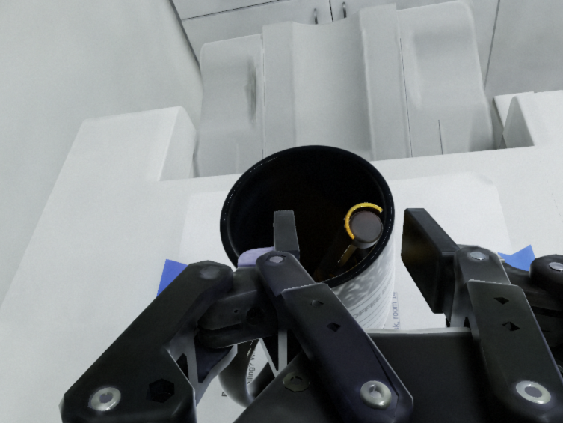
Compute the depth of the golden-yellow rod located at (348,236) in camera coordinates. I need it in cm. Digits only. 18.1
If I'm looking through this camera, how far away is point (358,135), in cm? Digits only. 54.5
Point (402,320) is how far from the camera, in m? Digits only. 0.348
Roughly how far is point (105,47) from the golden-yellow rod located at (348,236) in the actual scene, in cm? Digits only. 96.5
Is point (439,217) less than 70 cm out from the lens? Yes
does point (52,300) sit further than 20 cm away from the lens Yes
